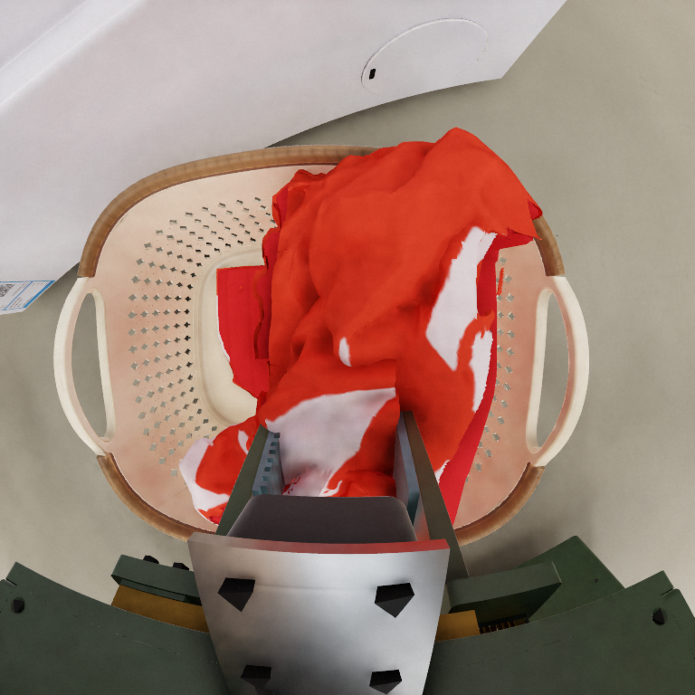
the laundry basket near column 156, row 500 further than 50 cm from cam Answer: no
Estimate depth: the point at column 44, row 547. Answer: Close to 36.9 cm.
Please tell me the depth of the point at column 459, row 305 as seen from the camera. Answer: Maybe 10.4 cm.
What is the distance between the camera and the point at column 142, row 12? Answer: 7.6 cm or so.
Depth reading at the point at column 418, row 388? Answer: That's 12.0 cm.
What depth would a depth sensor at the camera report for the point at column 313, row 404? Answer: 11.2 cm or so.
Say whether the point at column 245, row 234 is located less than 20 cm from the camera that shot this. Answer: no
